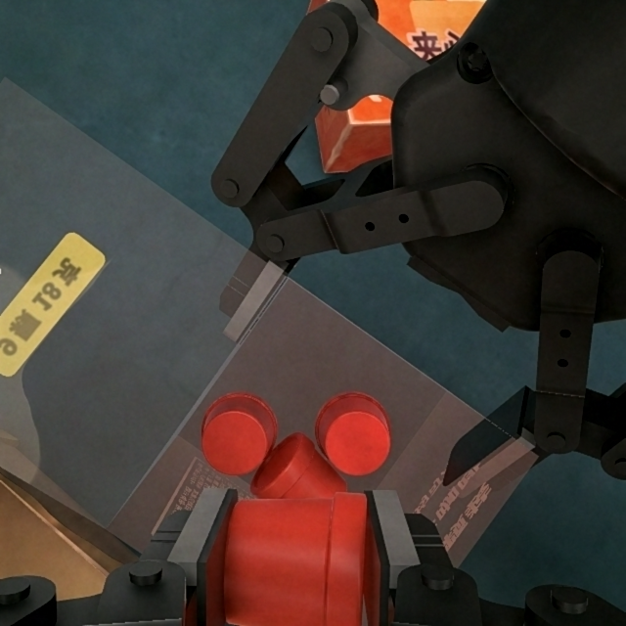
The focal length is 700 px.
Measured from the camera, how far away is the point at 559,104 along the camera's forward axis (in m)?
0.125

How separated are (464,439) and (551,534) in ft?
0.523

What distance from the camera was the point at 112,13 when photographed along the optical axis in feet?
1.212

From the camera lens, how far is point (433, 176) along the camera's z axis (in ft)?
0.542

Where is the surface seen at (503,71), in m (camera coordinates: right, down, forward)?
(0.036, -0.046, 0.133)

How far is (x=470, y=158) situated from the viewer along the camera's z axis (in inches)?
6.29

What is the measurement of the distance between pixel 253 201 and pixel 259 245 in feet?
0.040

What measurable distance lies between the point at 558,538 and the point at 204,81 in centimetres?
30.0

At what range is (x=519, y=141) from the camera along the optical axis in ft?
0.504

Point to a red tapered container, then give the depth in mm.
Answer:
(241, 448), 256 mm

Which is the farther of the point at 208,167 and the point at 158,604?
the point at 208,167

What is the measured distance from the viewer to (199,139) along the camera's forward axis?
36.4cm

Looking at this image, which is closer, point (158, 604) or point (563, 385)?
point (158, 604)

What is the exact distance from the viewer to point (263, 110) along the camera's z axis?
170mm

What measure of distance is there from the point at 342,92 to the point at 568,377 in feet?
0.293

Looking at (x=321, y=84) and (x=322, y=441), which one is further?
(x=322, y=441)

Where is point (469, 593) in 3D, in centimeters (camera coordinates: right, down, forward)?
(2.3, 4.2, 10.4)

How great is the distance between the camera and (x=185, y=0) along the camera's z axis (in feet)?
1.244
